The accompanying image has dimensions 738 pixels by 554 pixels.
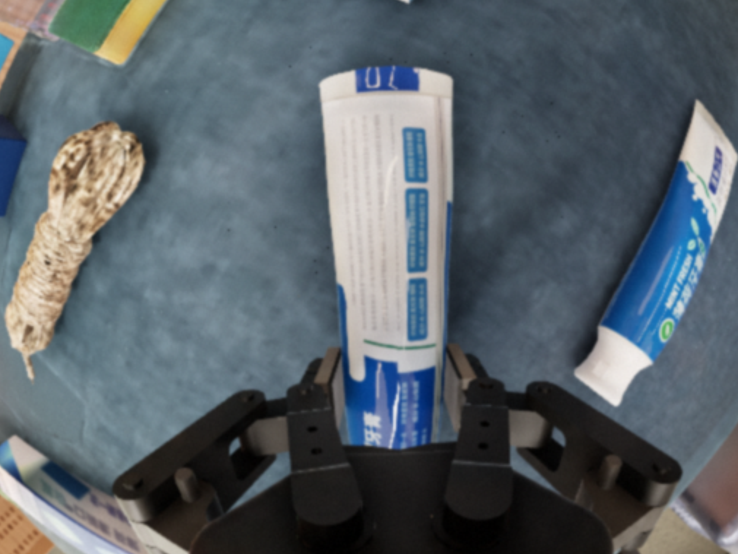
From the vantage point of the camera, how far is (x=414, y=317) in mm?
125

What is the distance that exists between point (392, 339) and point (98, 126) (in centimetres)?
18.4

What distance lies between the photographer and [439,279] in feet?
0.425

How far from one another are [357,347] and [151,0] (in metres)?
0.227

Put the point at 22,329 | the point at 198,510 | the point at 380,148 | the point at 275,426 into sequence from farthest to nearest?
the point at 22,329, the point at 380,148, the point at 275,426, the point at 198,510

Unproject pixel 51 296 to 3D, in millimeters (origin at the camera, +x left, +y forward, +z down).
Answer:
(191, 155, 8)

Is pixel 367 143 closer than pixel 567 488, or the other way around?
pixel 567 488

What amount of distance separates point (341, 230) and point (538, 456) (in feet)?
0.339

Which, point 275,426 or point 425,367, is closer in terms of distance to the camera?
point 275,426

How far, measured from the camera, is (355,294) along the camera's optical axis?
128 millimetres

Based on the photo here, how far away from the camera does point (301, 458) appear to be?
0.068 meters

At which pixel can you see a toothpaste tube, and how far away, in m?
[648,303], 0.135 m

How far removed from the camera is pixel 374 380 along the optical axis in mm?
125

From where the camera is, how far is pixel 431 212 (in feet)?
0.413

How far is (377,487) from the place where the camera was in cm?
6.6

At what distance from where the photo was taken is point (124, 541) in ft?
0.587

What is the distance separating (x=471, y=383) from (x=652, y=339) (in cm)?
10.7

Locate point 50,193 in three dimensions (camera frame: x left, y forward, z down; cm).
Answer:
(16.5, 12.9, -4.6)
